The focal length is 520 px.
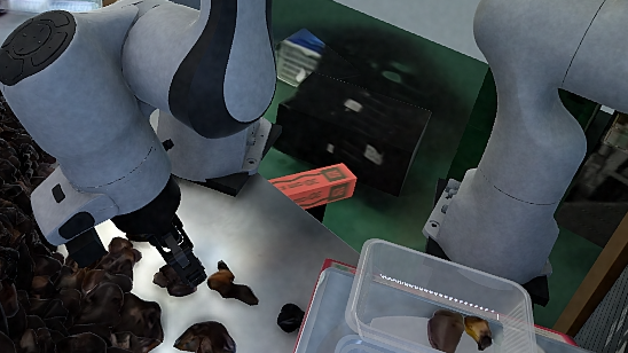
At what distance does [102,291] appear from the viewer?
600mm

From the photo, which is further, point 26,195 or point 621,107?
point 26,195

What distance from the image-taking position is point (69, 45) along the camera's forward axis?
37.3cm

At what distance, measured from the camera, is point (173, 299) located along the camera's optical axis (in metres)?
0.634

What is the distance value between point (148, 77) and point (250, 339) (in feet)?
1.087

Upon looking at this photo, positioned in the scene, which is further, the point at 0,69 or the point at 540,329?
the point at 540,329

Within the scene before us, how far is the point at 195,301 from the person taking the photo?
637 mm

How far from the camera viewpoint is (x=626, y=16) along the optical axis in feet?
1.709

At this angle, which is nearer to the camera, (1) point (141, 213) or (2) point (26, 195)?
(1) point (141, 213)

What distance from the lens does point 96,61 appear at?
1.298 feet

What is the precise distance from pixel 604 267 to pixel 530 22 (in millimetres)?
913

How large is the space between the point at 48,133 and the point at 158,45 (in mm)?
109

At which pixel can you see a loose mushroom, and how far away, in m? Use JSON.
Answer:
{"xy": [227, 285], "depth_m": 0.653}

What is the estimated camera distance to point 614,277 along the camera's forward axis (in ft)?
3.877

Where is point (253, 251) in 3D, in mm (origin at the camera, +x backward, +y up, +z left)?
(-716, -98, 82)

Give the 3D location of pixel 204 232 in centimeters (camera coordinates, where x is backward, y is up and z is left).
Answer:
(-72.8, -7.4, 15.1)

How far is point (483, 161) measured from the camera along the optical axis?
696 mm

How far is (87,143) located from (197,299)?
0.934ft
